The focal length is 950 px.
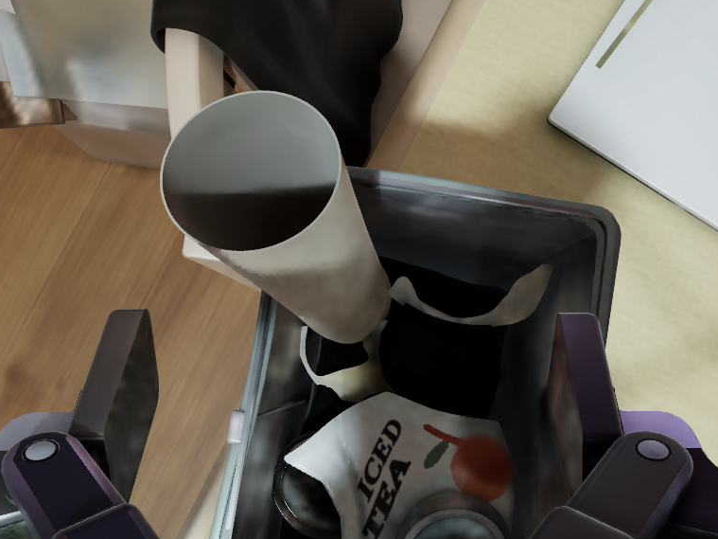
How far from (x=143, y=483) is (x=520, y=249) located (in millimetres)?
1118

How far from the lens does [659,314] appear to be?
0.762m

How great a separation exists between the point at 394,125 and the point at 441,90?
4.9 centimetres

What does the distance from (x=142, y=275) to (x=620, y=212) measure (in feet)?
3.075

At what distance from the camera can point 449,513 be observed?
444mm

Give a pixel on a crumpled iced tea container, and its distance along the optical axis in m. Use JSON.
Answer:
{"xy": [375, 454], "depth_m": 0.465}

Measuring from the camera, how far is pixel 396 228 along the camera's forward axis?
1.646ft

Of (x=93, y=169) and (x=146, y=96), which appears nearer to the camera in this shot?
(x=146, y=96)

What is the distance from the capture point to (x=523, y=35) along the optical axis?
2.603 ft

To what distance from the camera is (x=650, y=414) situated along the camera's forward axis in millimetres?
156

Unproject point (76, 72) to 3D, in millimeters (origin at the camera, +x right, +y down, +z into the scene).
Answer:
(-351, -244, 1181)

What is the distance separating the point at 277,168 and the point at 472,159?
473 millimetres

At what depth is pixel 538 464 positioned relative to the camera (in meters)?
0.451

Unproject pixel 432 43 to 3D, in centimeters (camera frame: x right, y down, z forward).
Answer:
(6.2, -19.1, 79.9)

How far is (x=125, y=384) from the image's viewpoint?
163mm

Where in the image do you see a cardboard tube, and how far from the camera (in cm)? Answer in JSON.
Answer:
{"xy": [274, 211], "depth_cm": 36.8}

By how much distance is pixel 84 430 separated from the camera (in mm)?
150

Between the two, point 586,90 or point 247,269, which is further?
point 586,90

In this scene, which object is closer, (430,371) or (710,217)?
(430,371)
